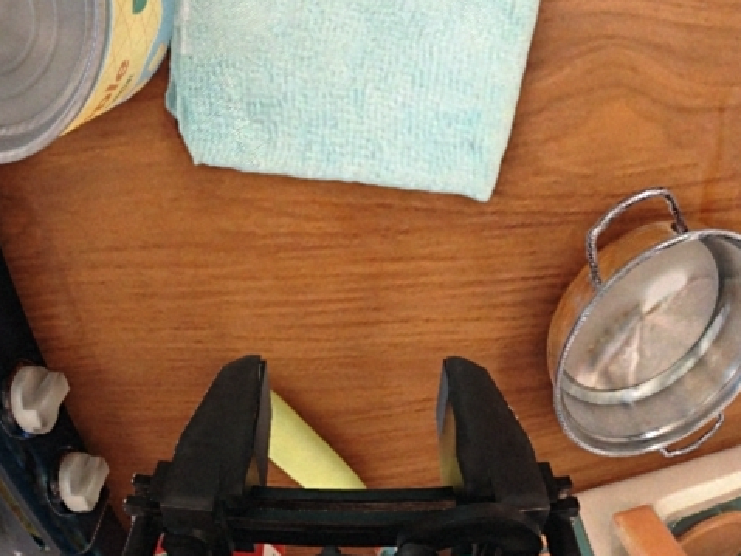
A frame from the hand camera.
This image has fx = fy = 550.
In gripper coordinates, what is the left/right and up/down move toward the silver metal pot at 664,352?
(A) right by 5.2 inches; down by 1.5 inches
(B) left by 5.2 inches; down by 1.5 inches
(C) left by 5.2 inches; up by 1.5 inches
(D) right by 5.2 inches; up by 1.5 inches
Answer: A
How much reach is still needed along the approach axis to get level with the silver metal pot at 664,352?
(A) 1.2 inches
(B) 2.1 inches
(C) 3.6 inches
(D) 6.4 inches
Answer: B
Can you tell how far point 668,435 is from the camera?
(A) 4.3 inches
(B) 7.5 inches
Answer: B
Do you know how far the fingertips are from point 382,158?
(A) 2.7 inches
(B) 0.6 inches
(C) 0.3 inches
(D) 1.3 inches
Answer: A
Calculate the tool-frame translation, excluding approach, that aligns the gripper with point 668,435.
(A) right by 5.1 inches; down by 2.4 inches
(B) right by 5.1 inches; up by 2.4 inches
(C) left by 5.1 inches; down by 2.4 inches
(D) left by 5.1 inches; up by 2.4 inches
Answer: A
